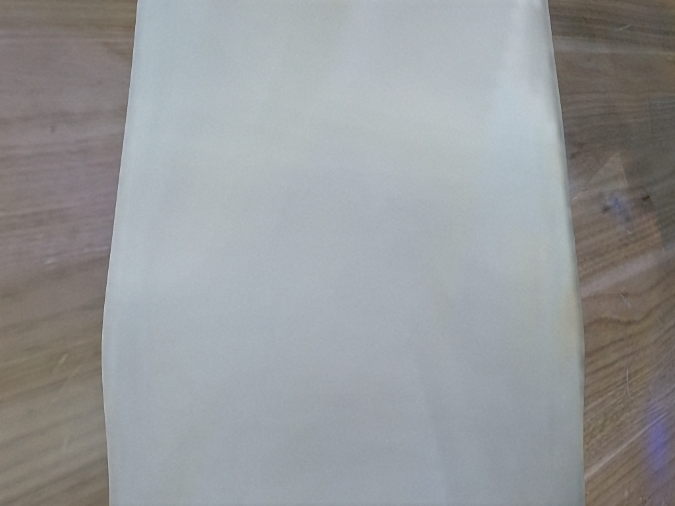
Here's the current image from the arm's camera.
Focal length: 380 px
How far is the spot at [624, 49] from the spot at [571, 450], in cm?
38.8 centimeters
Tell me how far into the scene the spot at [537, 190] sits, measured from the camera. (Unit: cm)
7.3 centimeters
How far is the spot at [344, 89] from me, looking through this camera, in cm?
7.3 centimeters
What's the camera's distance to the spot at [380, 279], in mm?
69 millimeters
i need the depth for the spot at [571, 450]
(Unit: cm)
6.8 centimeters
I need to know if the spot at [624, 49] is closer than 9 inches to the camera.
No
